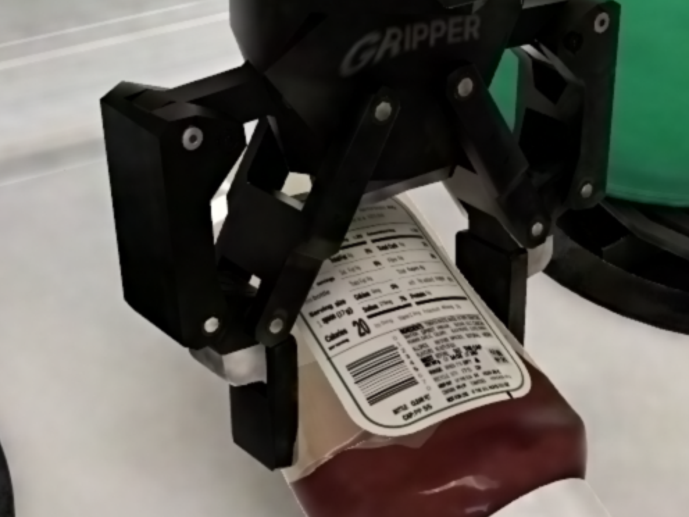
Tell me how far into the scene the spot at pixel (663,132) sits, measured from the camera. Tell me briefly.
Answer:
It's 26.5 in away.
Ranking the spot at pixel (661,325) and the spot at pixel (264,452) by distance from the camera, which comes out farther? Tell me briefly.
Answer:
The spot at pixel (661,325), by depth.
If I'm looking through this camera, how far away is the spot at pixel (603,143)? Tell me briefly.
Answer:
Around 19.3 in.
Depth check: is the spot at pixel (631,339) in front of the spot at pixel (313,96) from the camera's point of view? Write 1 for yes and 0 for no.
Answer:
0
Depth of the spot at pixel (686,502) from the viewer? Tell me briefly.
Answer:
Roughly 21.7 in.
